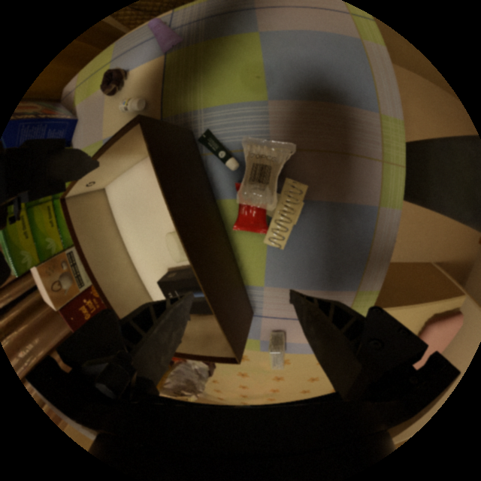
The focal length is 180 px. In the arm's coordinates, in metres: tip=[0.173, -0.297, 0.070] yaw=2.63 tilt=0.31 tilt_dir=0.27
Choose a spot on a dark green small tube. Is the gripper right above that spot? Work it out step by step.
Dark green small tube: at (210, 141)
Spot straight below the gripper: (263, 231)
Offset right in the image ≈ -0.075 m
Offset up in the image ≈ 0.134 m
Image right, in the arm's axes = (cos(yaw), sin(yaw)) = (cos(2.63), sin(2.63)) = (-0.872, 0.490)
Image up, in the arm's axes = (-sin(yaw), cos(yaw)) = (-0.490, -0.872)
Move = offset right * image right + offset up * image up = -0.075 * (-0.872, 0.490) + 0.134 * (-0.490, -0.872) = (0.000, -0.154) m
New position = tip + move = (0.173, -0.297) + (0.000, -0.154) = (0.173, -0.451) m
Length of the move = sqrt(0.000^2 + (-0.154)^2) = 0.154 m
Lined up (within 0.02 m)? 0.154 >= 0.02, so no
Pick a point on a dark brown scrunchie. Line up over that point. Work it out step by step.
Dark brown scrunchie: at (107, 87)
Spot straight below the gripper: (263, 231)
Offset right in the image ≈ -0.290 m
Offset up in the image ≈ 0.297 m
Image right, in the arm's axes = (cos(yaw), sin(yaw)) = (cos(2.63), sin(2.63)) = (-0.872, 0.490)
Image up, in the arm's axes = (-sin(yaw), cos(yaw)) = (-0.490, -0.872)
Move = offset right * image right + offset up * image up = -0.290 * (-0.872, 0.490) + 0.297 * (-0.490, -0.872) = (0.107, -0.401) m
New position = tip + move = (0.173, -0.297) + (0.107, -0.401) = (0.280, -0.698) m
Length of the move = sqrt(0.107^2 + (-0.401)^2) = 0.415 m
Lined up before the move (within 0.02 m)? 0.415 >= 0.02, so no
